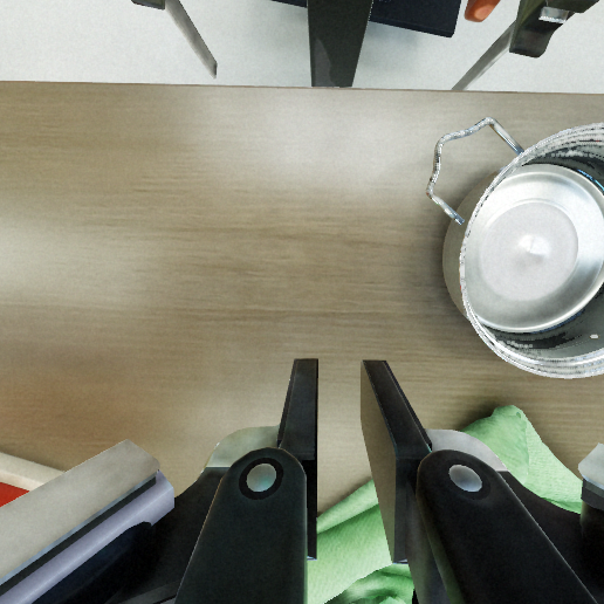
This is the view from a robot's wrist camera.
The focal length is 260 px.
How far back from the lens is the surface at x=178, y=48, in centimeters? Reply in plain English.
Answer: The surface at x=178, y=48 sits 67.2 centimeters from the camera.
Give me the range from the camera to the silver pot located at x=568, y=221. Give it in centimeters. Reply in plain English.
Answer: The camera sees the silver pot located at x=568, y=221 at a depth of 11.4 centimeters.
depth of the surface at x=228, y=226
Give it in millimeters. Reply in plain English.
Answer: In camera coordinates, the surface at x=228, y=226 has a depth of 129 millimeters.
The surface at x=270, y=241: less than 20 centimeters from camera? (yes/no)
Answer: yes
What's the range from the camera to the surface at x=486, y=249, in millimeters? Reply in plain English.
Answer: From the lens, the surface at x=486, y=249 is about 121 millimeters away.
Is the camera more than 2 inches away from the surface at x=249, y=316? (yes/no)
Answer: yes
